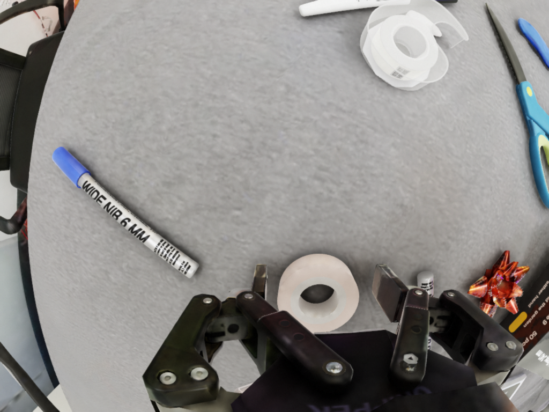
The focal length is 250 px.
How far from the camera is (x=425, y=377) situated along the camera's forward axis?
57 millimetres

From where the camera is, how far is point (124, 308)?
19.2 cm

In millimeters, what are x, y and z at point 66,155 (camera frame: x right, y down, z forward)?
(-177, -43, 159)

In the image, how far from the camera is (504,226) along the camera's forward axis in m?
0.152

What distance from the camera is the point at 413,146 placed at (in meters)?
0.150

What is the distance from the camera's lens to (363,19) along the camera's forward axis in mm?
137

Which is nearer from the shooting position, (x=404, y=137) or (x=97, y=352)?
(x=404, y=137)

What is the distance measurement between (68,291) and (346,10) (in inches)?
14.48

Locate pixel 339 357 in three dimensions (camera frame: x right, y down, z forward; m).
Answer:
(0.020, 0.046, 0.065)

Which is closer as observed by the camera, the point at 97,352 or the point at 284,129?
the point at 284,129

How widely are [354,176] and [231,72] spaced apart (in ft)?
0.354

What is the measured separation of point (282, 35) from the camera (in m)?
0.144

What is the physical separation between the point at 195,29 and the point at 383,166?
167 mm

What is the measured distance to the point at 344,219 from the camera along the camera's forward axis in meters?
0.163

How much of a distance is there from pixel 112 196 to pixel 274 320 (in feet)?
0.520

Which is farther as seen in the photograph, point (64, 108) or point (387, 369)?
point (64, 108)

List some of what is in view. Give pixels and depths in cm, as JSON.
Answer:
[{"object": "marker", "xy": [126, 221], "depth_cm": 16.1}, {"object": "red bow", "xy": [502, 287], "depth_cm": 14.7}, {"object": "tape roll", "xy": [336, 273], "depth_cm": 14.7}, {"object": "clear tape", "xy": [399, 56], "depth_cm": 11.8}]

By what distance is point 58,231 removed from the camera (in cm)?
18.7
